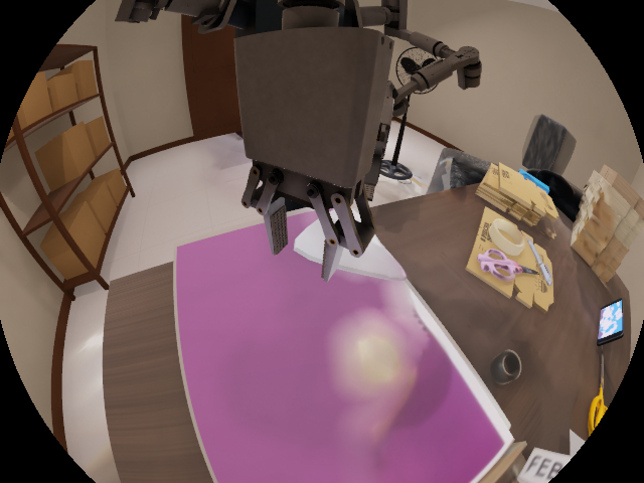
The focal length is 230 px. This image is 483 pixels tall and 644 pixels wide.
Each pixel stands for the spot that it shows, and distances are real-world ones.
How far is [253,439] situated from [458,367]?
0.664ft

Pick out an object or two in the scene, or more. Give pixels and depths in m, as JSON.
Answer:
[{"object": "pink scissors", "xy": [484, 262], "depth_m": 0.323}]

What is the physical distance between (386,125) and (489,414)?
0.427 metres

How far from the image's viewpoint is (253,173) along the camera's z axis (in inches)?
6.94

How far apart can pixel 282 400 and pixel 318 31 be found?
0.253 metres

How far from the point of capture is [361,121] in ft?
0.349

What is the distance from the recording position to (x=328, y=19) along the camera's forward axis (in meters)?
0.083

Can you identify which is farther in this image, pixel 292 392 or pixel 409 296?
pixel 409 296

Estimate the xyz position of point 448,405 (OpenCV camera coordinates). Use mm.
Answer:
(118, 152, 151)

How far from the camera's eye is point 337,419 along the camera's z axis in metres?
0.148

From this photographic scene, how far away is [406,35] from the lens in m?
0.524

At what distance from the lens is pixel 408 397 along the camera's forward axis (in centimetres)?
16.1

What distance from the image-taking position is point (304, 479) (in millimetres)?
107

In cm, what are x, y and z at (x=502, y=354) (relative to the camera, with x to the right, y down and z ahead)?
(22.0, 13.8, 19.2)

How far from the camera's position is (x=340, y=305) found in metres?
0.231

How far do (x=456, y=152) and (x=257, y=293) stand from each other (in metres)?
1.534

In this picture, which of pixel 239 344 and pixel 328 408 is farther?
pixel 239 344

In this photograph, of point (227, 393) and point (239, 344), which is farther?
point (239, 344)
